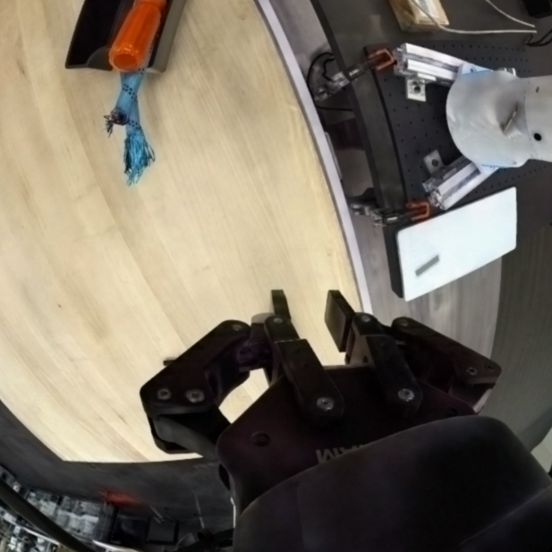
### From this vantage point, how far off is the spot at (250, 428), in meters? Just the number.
0.070

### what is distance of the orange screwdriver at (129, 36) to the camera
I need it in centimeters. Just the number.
12.9

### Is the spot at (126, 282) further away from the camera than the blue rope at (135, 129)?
yep

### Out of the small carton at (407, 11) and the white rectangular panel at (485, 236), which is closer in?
small carton

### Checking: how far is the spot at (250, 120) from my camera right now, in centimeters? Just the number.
25.5

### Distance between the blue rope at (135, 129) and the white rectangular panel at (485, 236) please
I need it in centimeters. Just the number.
63.0

